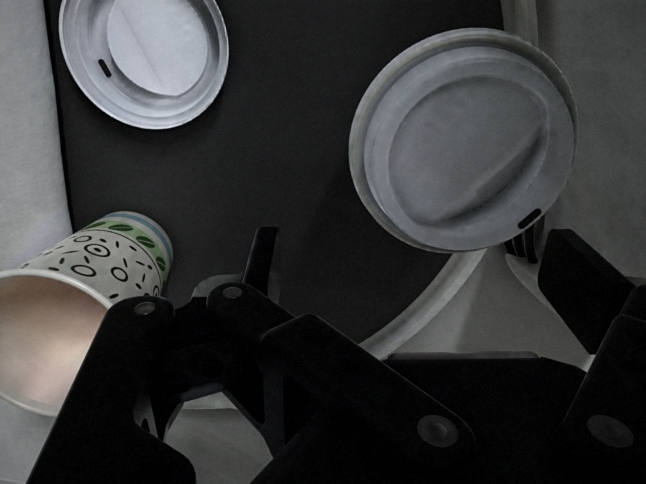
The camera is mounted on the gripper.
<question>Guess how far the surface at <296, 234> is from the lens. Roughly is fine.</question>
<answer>The z-distance from the camera to the surface at <296, 234> is 34 cm.</answer>
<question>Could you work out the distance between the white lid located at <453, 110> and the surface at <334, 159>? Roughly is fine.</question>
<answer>In the real scene, the white lid located at <453, 110> and the surface at <334, 159> are separated by 14 cm, point to point.</answer>
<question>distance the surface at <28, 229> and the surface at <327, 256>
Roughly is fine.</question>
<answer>The surface at <28, 229> and the surface at <327, 256> sit about 19 cm from each other.</answer>
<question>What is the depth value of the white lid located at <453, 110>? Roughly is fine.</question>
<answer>Looking through the camera, the white lid located at <453, 110> is about 18 cm away.</answer>
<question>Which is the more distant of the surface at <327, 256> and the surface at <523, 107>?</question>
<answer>Of the pair the surface at <327, 256> and the surface at <523, 107>, the one farther out is the surface at <327, 256>.</answer>
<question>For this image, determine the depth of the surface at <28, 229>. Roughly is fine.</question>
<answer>Looking through the camera, the surface at <28, 229> is about 29 cm away.</answer>
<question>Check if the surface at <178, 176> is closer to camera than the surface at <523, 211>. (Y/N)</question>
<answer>N</answer>
